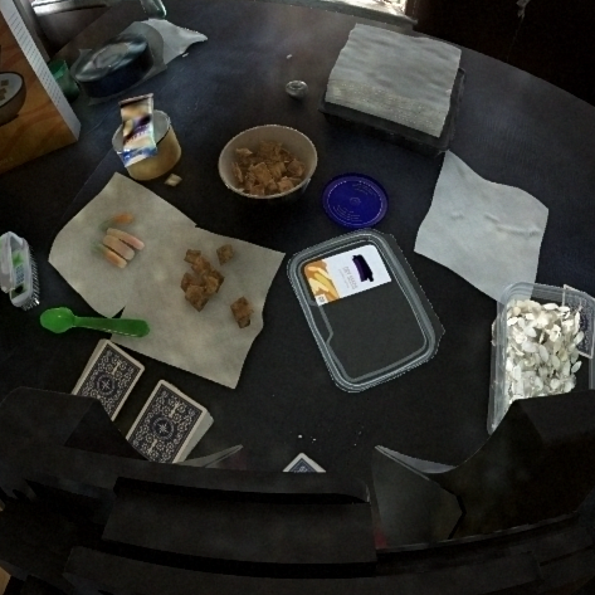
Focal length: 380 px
I'm checking: the transparent lid located at (396,333) further than 60 cm from the camera?
[A] No [B] Yes
A

hey which is further back, the white napkin located at (481,222) or the point at (32,518)
[A] the white napkin located at (481,222) [B] the point at (32,518)
A

What's the camera's distance to the white paper located at (216,341)?
[A] 39.9 cm [B] 66.6 cm
A

What's the depth of the point at (510,355) in this frame?
[A] 35.2 cm [B] 69.7 cm
A

Of the two, the point at (489,33) and the point at (381,186), which is closest to the camera?
[A] the point at (489,33) [B] the point at (381,186)
B

What's the z-distance of the point at (390,62) from the camera?
[A] 44.6 cm [B] 75.1 cm [C] 126.7 cm [D] 213.7 cm
A

